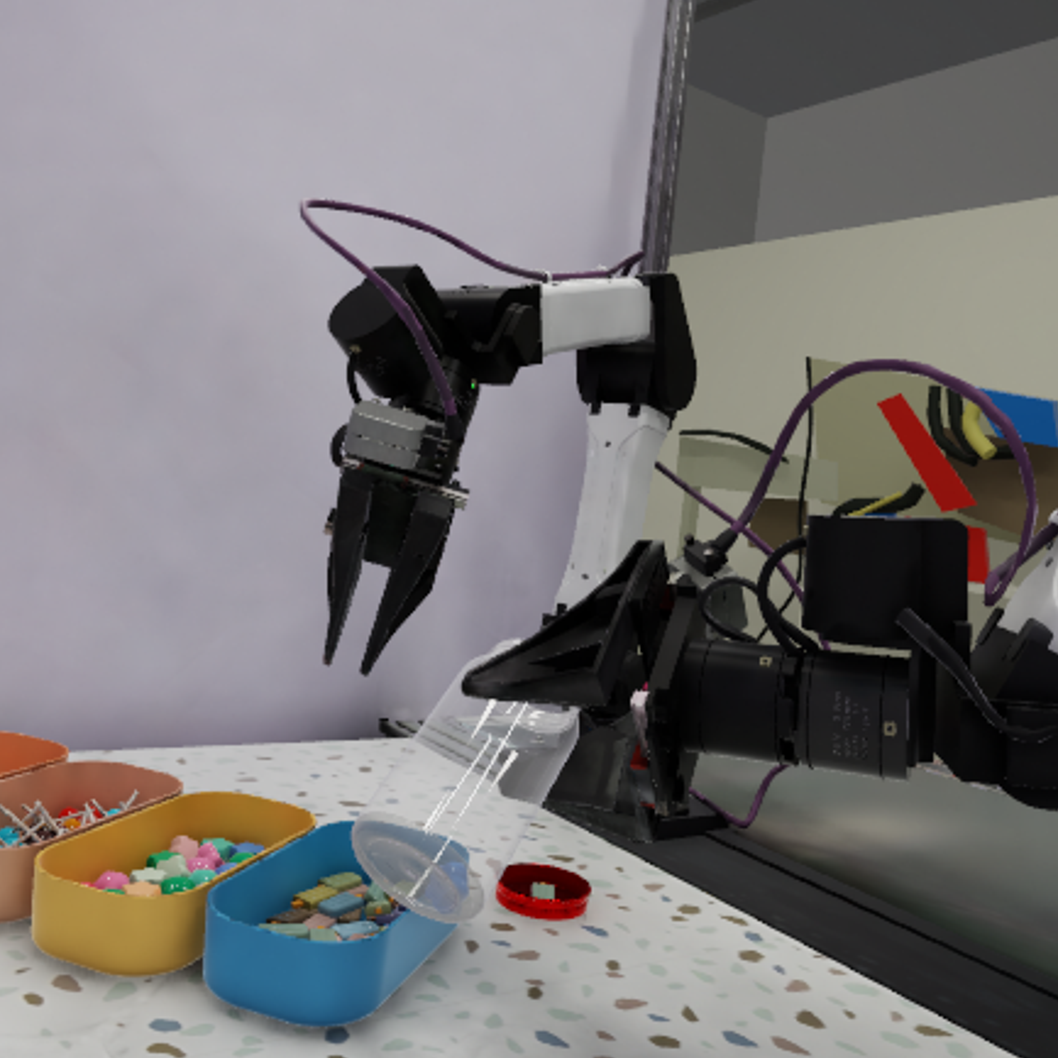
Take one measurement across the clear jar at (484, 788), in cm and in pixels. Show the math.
Actual size ~ 6.9 cm
Edge pixels: (413, 739), (532, 822)
Size in the image = sqrt((532 - 413)**2 + (822 - 739)**2) = 145 px
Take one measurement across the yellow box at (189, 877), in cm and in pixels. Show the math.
Actual size ~ 17.3 cm
Edge pixels: (31, 939), (314, 829)
Size in the image = sqrt((314 - 31)**2 + (939 - 829)**2) = 304 px
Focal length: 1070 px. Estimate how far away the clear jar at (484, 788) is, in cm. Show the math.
Distance from the camera = focal length * actual size / size in the image = 1070 * 6.9 / 145 = 50.9 cm
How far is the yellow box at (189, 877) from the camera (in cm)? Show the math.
Distance from the camera = focal length * actual size / size in the image = 1070 * 17.3 / 304 = 60.9 cm
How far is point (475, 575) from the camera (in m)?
1.248
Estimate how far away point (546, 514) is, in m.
1.302
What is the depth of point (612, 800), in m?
0.551
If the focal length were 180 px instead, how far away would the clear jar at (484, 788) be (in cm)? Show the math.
Distance from the camera = focal length * actual size / size in the image = 180 * 6.9 / 145 = 8.6 cm
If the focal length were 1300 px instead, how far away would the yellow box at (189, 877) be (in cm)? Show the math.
Distance from the camera = focal length * actual size / size in the image = 1300 * 17.3 / 304 = 74.0 cm
